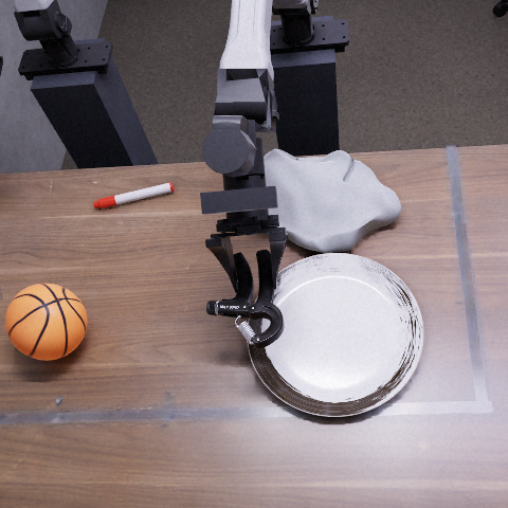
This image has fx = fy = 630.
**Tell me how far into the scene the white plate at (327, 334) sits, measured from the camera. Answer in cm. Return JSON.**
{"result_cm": 94}

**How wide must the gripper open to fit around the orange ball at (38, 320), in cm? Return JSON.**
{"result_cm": 12}

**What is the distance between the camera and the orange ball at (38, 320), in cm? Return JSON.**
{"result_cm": 90}

